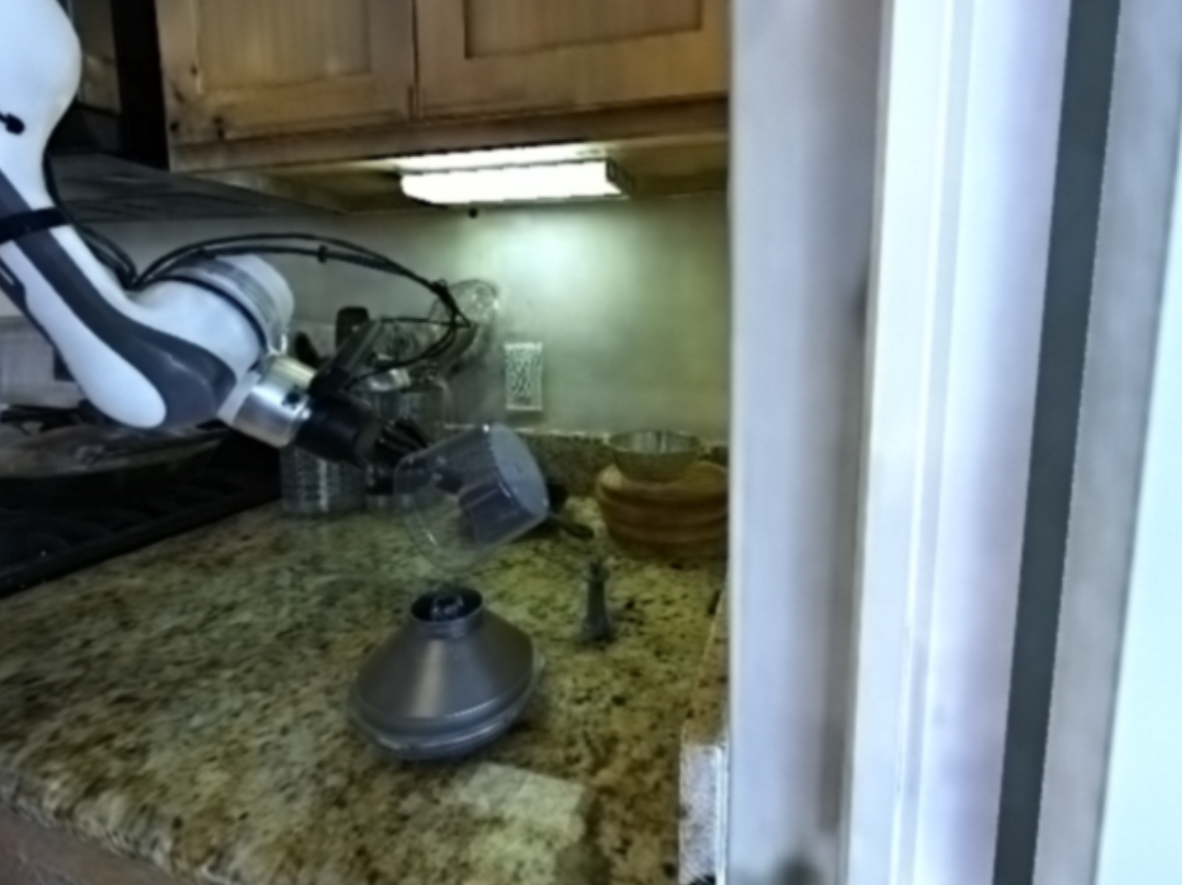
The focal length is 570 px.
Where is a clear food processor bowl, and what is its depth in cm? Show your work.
Pixel: (450, 490)
Endpoints: (406, 529), (536, 464)
Size in pixels = √((536 − 406)² + (529 − 464)²) = 145 px
Real size ≈ 14.7 cm
Depth = focal length × real size ÷ size in pixels = 570 × 14.7 ÷ 145 = 57.8 cm
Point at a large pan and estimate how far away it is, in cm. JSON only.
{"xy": [79, 496], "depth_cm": 73.2}
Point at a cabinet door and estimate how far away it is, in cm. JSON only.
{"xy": [260, 23], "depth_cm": 66.1}
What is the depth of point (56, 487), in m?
0.715
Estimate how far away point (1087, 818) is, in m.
0.193
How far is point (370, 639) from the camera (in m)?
0.524
